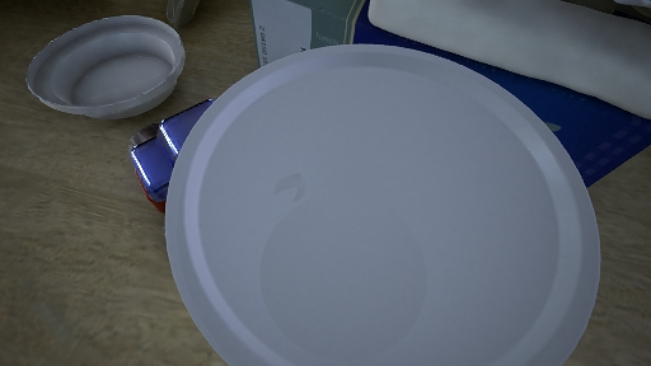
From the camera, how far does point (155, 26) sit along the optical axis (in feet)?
0.756

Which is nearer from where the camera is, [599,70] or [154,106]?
[599,70]

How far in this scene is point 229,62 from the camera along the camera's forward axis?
0.788 ft

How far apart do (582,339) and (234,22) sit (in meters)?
0.301

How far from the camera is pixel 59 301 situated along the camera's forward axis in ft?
0.504

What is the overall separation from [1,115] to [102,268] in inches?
5.34

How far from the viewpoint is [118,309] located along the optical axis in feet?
0.502

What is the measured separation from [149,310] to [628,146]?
0.219 m

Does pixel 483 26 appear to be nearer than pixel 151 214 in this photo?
Yes

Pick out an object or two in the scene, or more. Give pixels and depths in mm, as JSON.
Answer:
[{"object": "small white round container", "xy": [78, 76], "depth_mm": 224}]

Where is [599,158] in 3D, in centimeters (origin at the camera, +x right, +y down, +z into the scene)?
(12.0, -1.1, 14.5)

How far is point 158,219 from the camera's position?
6.94 inches

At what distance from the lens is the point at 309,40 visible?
0.171 metres

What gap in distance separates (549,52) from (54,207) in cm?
24.3

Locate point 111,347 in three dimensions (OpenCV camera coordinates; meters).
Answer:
(-0.094, 0.072, 0.145)

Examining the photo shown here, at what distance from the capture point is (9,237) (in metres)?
0.169

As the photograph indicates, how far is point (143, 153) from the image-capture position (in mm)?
146

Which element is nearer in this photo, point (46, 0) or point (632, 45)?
point (632, 45)
